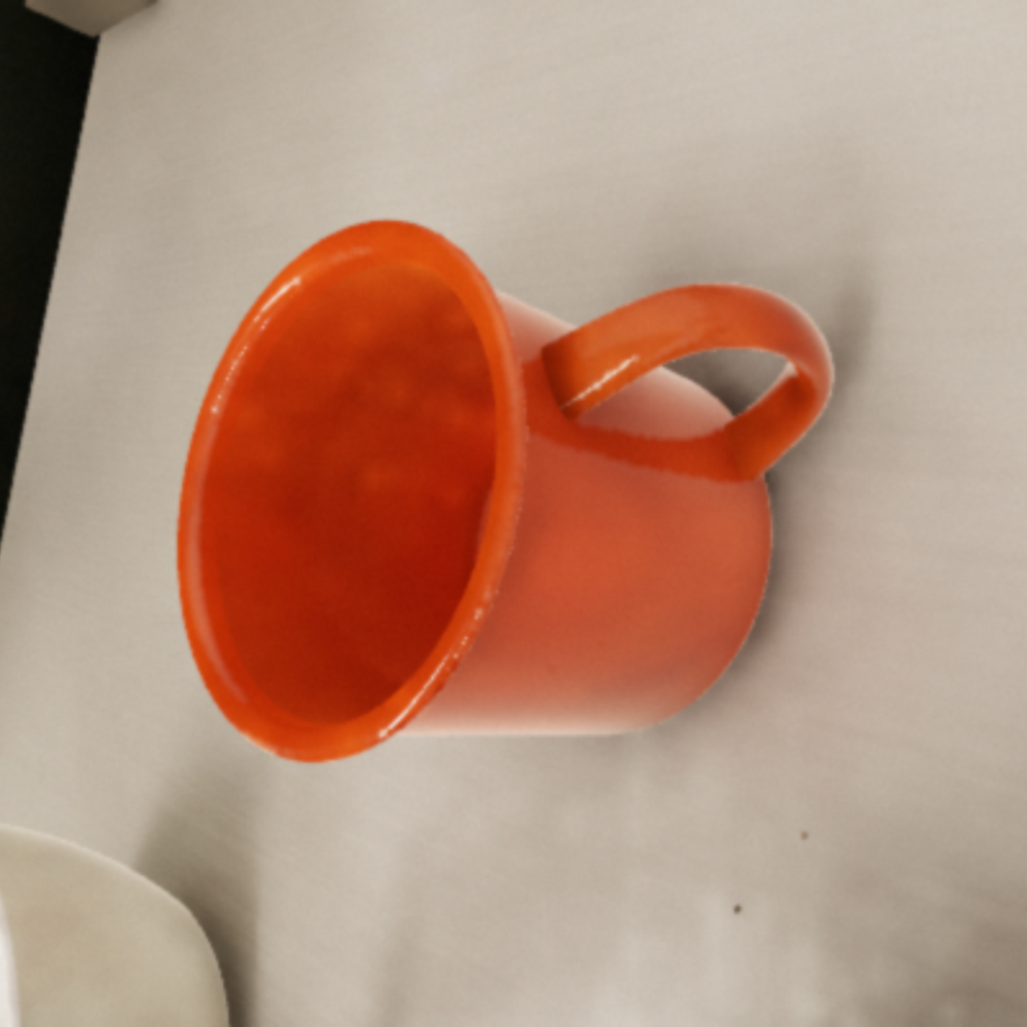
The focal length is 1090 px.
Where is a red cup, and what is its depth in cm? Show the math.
Location: (332, 612)
Edges: (187, 461), (770, 569)
Apparent span = √((770 − 187)² + (569 − 461)²) = 593 px
Real span ≈ 11.3 cm
Distance from the camera = focal length × real span ÷ apparent span = 1090 × 11.3 ÷ 593 = 20.8 cm
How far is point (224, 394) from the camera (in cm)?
21.5
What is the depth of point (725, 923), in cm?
20.1
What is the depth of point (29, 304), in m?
0.576
